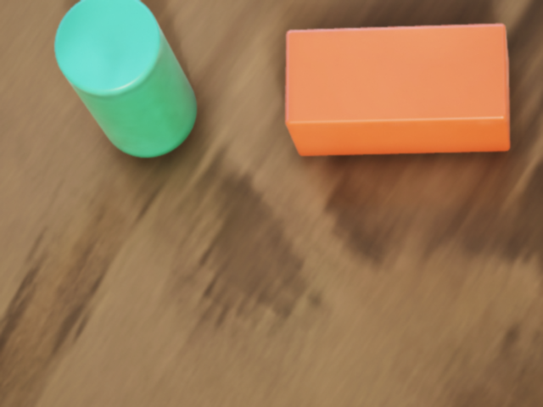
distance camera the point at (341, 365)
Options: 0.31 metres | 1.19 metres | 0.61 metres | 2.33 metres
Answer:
0.61 metres
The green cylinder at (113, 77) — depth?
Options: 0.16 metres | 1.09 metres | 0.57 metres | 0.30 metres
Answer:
0.57 metres
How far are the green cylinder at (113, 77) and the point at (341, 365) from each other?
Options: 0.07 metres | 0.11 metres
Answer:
0.11 metres
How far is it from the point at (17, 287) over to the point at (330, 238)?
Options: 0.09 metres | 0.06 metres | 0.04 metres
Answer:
0.09 metres
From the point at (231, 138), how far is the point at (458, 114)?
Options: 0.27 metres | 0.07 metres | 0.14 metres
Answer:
0.07 metres
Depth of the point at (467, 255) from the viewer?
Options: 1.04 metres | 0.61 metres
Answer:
0.61 metres
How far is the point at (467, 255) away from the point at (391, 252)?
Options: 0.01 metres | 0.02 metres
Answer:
0.02 metres
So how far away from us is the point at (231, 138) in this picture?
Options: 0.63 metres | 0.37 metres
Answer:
0.63 metres
